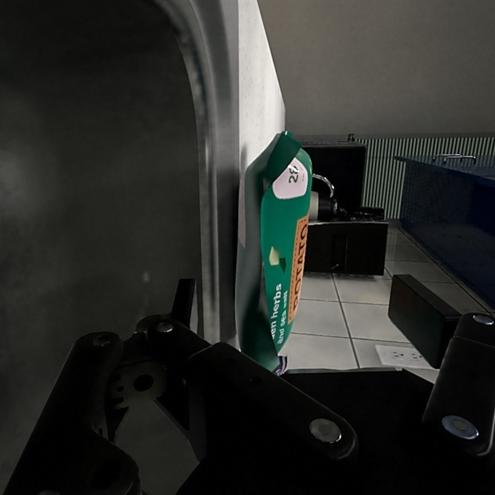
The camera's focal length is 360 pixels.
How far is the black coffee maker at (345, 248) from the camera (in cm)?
128.4
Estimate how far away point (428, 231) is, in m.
1.528
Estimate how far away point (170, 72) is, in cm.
16.5
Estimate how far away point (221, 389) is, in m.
0.081
